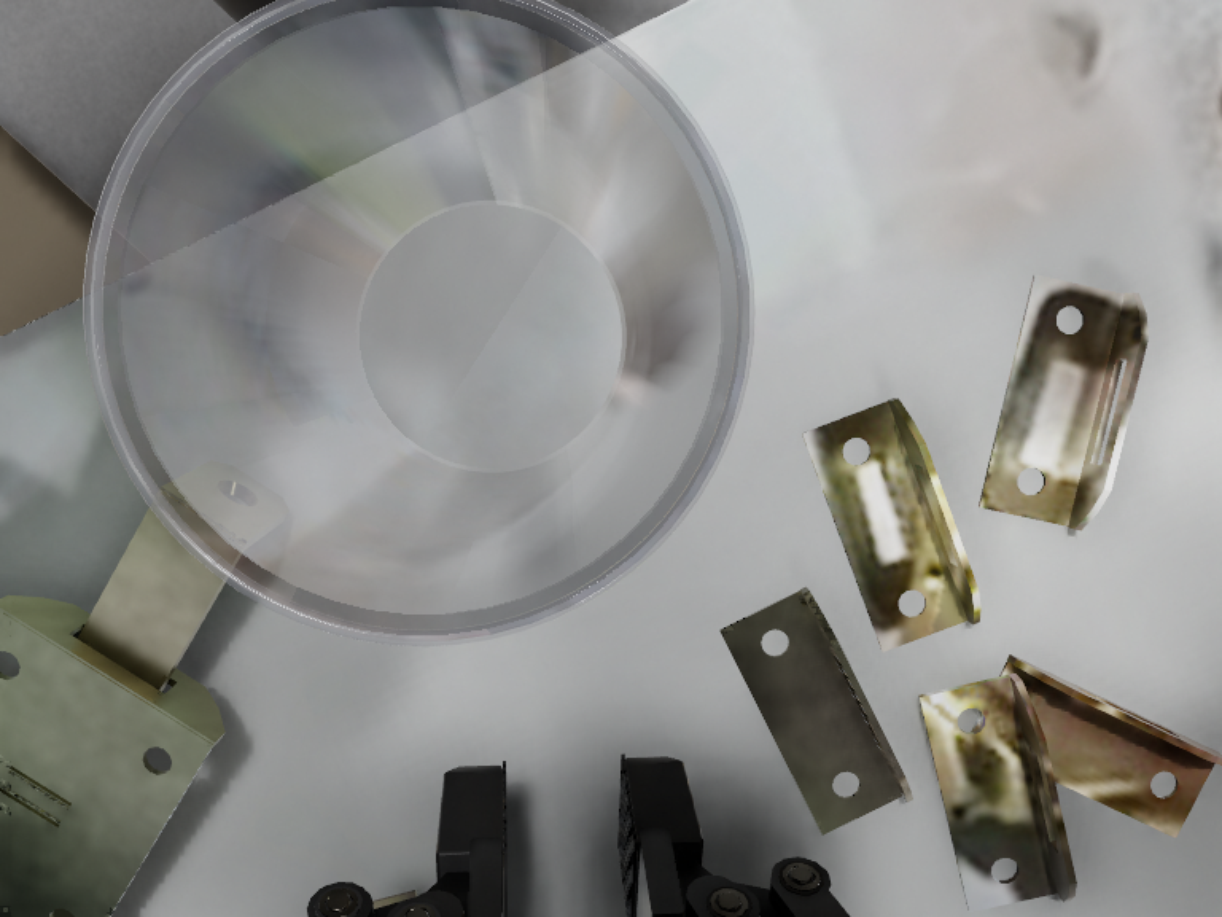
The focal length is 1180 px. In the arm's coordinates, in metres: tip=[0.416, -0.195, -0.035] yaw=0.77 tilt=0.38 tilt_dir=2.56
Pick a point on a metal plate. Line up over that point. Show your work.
Metal plate: pixel (801, 698)
Going straight down, the gripper lands at: (569, 726)
Gap right in the image ≈ 0.040 m
Gap up in the image ≈ 0.003 m
Image right, in the arm's axes = (cos(yaw), sin(yaw)) = (cos(0.77), sin(0.77)) = (0.718, 0.696)
Image up, in the arm's axes = (-sin(yaw), cos(yaw)) = (-0.696, 0.718)
Move = gap right * image right + gap up * image up = 0.040 * (0.718, 0.696) + 0.003 * (-0.696, 0.718) = (0.027, 0.030) m
New position = tip + move = (0.416, -0.195) + (0.027, 0.030) = (0.443, -0.165) m
Distance to move = sqrt(0.027^2 + 0.030^2) = 0.040 m
Lined up to begin with (within 0.02 m)? 0.040 >= 0.02, so no
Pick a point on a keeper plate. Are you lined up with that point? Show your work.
Keeper plate: pixel (1108, 757)
Going straight down, the gripper lands at: (569, 726)
Gap right in the image ≈ 0.091 m
Gap up in the image ≈ -0.008 m
Image right, in the arm's axes = (cos(yaw), sin(yaw)) = (cos(0.77), sin(0.77)) = (0.718, 0.696)
Image up, in the arm's axes = (-sin(yaw), cos(yaw)) = (-0.696, 0.718)
Move = gap right * image right + gap up * image up = 0.091 * (0.718, 0.696) + (-0.008) * (-0.696, 0.718) = (0.071, 0.058) m
New position = tip + move = (0.416, -0.195) + (0.071, 0.058) = (0.487, -0.137) m
Distance to move = sqrt(0.071^2 + 0.058^2) = 0.092 m
Lined up (within 0.02 m)? 0.092 >= 0.02, so no
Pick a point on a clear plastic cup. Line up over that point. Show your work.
Clear plastic cup: pixel (333, 273)
Going straight down, the gripper lands at: (569, 726)
Gap right in the image ≈ -0.034 m
Gap up in the image ≈ 0.076 m
Image right, in the arm's axes = (cos(yaw), sin(yaw)) = (cos(0.77), sin(0.77)) = (0.718, 0.696)
Image up, in the arm's axes = (-sin(yaw), cos(yaw)) = (-0.696, 0.718)
Move = gap right * image right + gap up * image up = -0.034 * (0.718, 0.696) + 0.076 * (-0.696, 0.718) = (-0.077, 0.031) m
New position = tip + move = (0.416, -0.195) + (-0.077, 0.031) = (0.339, -0.164) m
Distance to move = sqrt((-0.077)^2 + 0.031^2) = 0.083 m
Lined up to begin with (within 0.02 m)? 0.083 >= 0.02, so no
